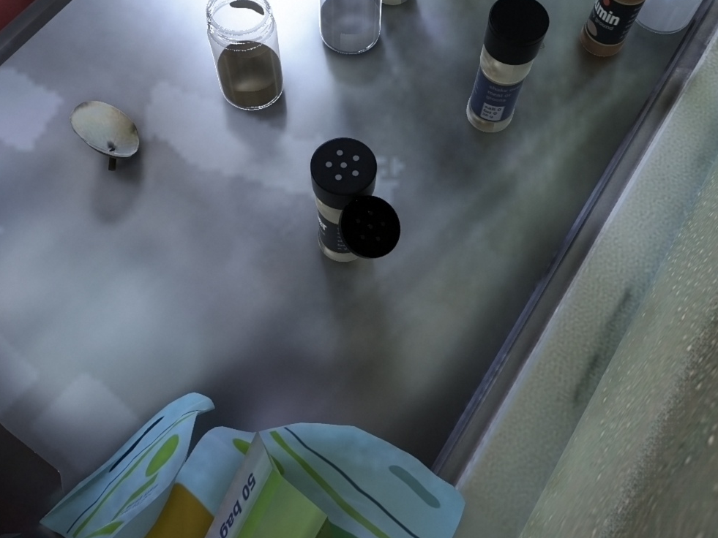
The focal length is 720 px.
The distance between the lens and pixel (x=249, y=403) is 49.7 centimetres.
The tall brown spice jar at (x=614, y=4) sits 56.3 centimetres from the camera.
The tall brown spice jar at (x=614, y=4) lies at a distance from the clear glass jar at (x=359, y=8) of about 20.2 centimetres.
